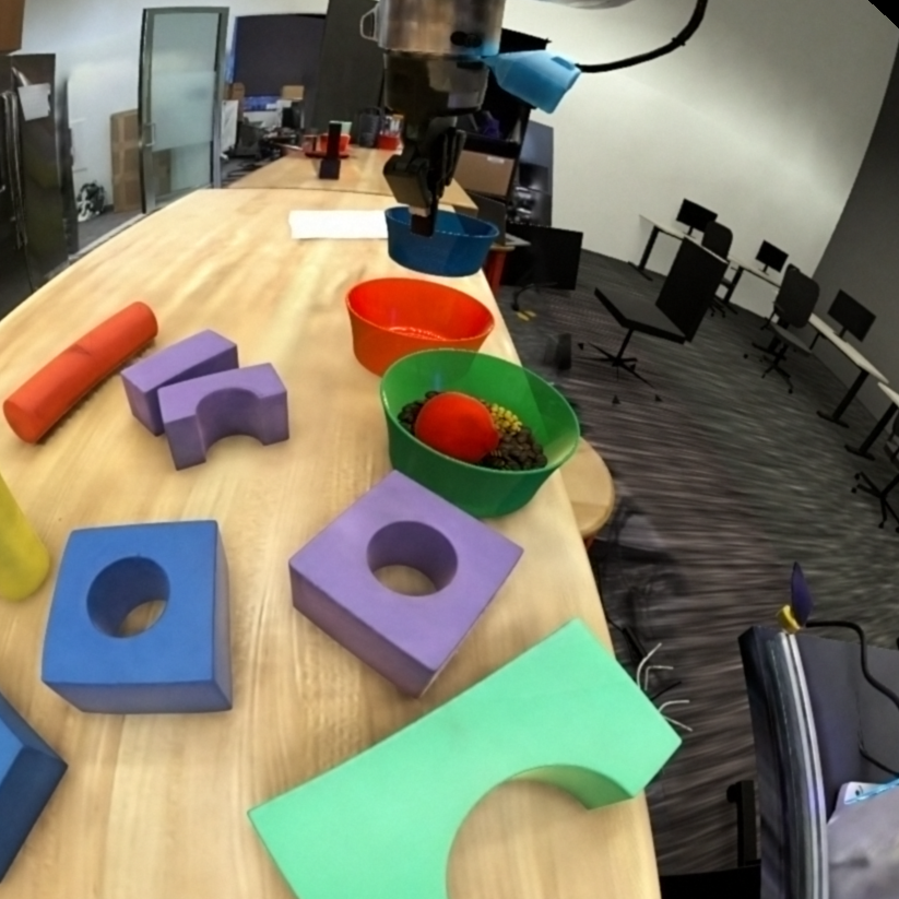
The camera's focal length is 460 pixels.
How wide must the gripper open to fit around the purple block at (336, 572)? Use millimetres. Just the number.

76

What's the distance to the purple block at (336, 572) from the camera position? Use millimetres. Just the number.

183

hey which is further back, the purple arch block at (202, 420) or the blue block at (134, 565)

purple arch block

